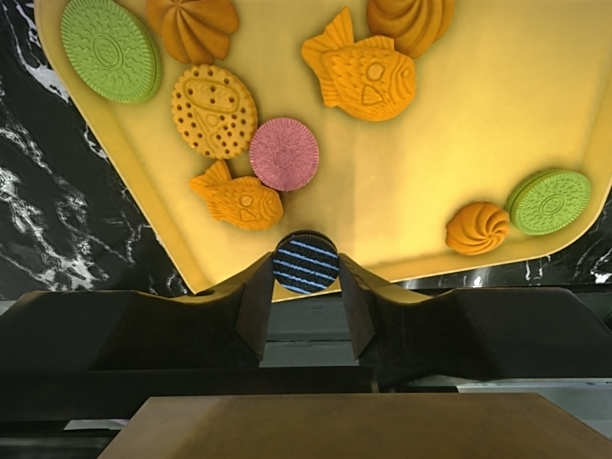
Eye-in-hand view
<question>Is the orange round cookie at (226, 114) on the gripper's right or left side?</question>
<answer>left</answer>
<question>Tell me whether the green round cookie at (114, 53) sits left of the fingers. (yes/no)</question>
<answer>Yes.</answer>
<question>Left of the end effector or right of it, where's the orange swirl cookie at (470, 229)?</question>
<answer>right</answer>
<question>In a straight line, how far is the pink round cookie at (291, 152) from the fingertips in cm? A rough figure will do. Just the number.</question>
<answer>7</answer>
<question>Does the end effector need a leftward or rightward shift to align with the orange fish-shaped cookie at (361, 71)?</question>
<answer>right</answer>
<question>What forward distance along the tool axis separates the fingertips from the orange swirl cookie at (470, 229) in cm? A rough figure will do. Just the number.</question>
<answer>1</answer>
